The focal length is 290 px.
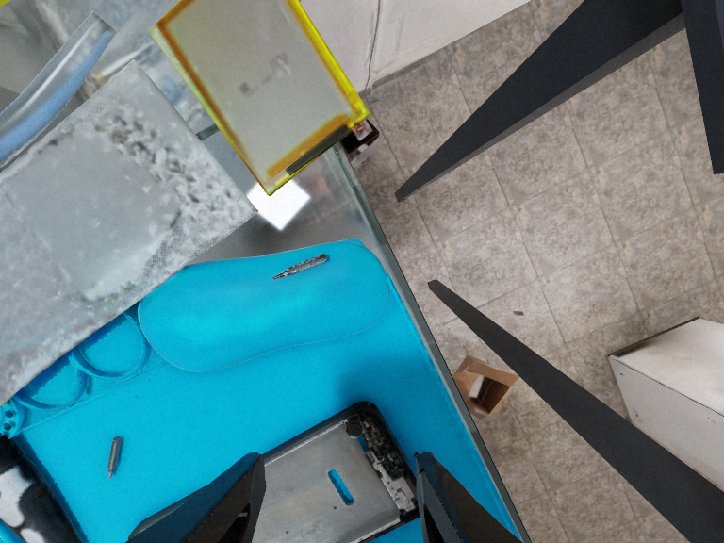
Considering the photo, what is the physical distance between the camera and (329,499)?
0.17 metres

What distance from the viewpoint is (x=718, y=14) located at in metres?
0.13

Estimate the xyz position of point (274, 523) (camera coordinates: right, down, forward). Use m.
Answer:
(-0.051, 0.147, 0.169)

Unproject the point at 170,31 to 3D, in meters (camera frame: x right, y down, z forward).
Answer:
(-0.088, -0.110, 0.134)

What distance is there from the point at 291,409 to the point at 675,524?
0.44 metres

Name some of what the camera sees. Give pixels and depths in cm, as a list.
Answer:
- bubble wrap pouch [59, 205]: 14.3 cm

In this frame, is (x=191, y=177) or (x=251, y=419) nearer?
(x=191, y=177)

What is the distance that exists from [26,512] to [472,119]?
539 millimetres

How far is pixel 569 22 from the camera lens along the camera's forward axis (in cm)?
21.4

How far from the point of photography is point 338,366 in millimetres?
158

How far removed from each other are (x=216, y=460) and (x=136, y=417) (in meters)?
0.05

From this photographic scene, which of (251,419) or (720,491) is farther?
(720,491)

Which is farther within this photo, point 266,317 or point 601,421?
point 601,421

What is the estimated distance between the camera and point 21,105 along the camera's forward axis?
0.433 ft

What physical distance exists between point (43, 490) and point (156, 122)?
0.21m

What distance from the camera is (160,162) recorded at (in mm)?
141

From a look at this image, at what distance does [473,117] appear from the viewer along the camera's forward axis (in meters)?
0.40

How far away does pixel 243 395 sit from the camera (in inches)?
6.36
